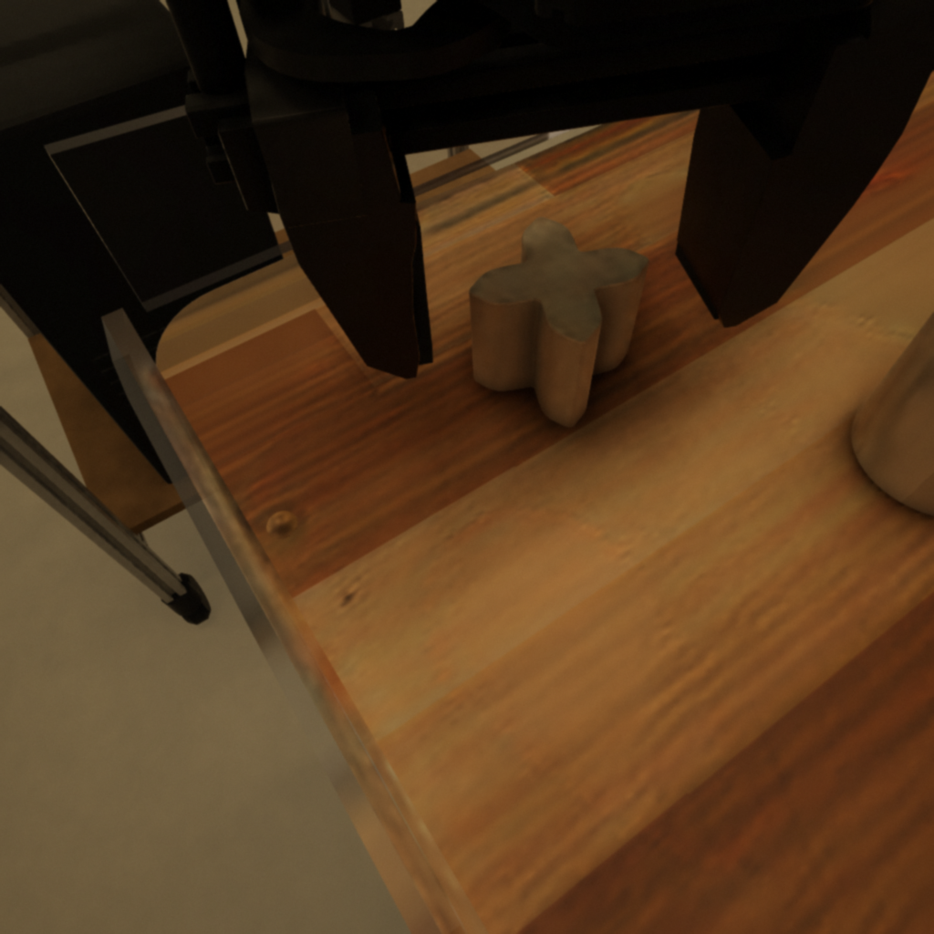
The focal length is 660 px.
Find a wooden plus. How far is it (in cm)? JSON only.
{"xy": [575, 337], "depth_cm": 11.0}
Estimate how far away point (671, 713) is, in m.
0.101
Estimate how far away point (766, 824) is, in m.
0.092
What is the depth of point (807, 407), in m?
0.130
